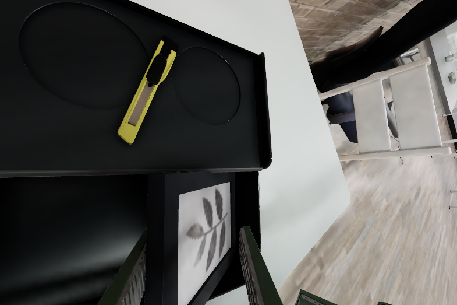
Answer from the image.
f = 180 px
[request] From this vantage point, how far off is the yellow utility knife located at (x=163, y=51)? [mm] Tell me briefly.
[reply] About 160 millimetres from the camera.
[request] How far do I shift left or right to line up with the yellow utility knife located at (x=163, y=51)? [mm] Tell me briefly.
[reply] Should be 31 millimetres to the left.
[request] up or down, tool frame, gripper line to the yellow utility knife located at (x=163, y=51), how far
[mm] Tell me briefly.
[reply] About 148 millimetres up.
